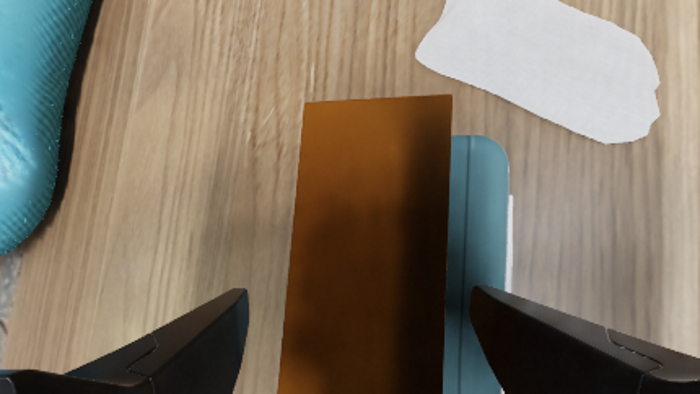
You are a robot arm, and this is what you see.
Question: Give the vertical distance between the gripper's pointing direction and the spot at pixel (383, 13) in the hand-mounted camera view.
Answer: 4.1 inches up

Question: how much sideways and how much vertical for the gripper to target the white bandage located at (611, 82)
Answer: 4.4 inches to the right, 2.6 inches up

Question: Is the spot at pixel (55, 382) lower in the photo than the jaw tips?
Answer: yes

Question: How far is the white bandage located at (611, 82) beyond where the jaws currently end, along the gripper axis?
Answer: 2.8 inches

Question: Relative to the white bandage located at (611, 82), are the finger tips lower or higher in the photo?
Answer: lower

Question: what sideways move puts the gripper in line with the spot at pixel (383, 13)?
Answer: 0.9 inches to the right

